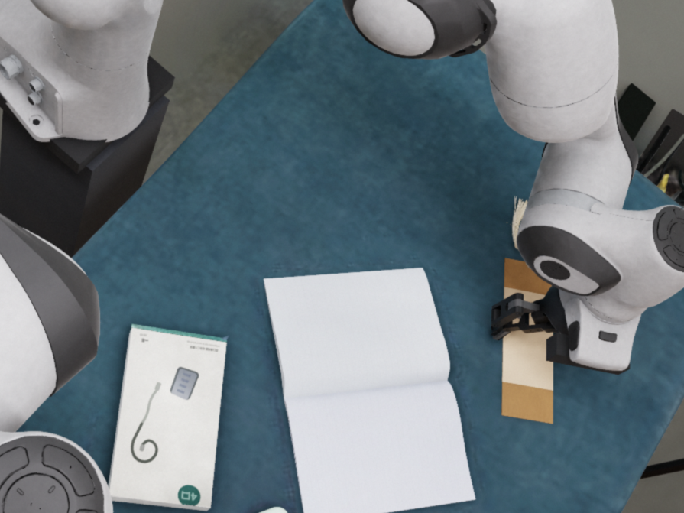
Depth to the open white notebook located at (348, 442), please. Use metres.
1.28 meters

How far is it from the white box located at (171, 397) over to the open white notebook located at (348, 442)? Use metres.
0.21 meters

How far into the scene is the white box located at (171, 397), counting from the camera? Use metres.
1.22 meters

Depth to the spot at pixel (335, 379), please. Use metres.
1.30 meters

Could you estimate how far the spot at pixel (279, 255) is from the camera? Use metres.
1.35 meters

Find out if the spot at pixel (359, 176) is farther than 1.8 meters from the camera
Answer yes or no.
no

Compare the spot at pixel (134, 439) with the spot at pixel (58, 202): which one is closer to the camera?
the spot at pixel (134, 439)

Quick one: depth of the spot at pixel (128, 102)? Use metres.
1.28 meters

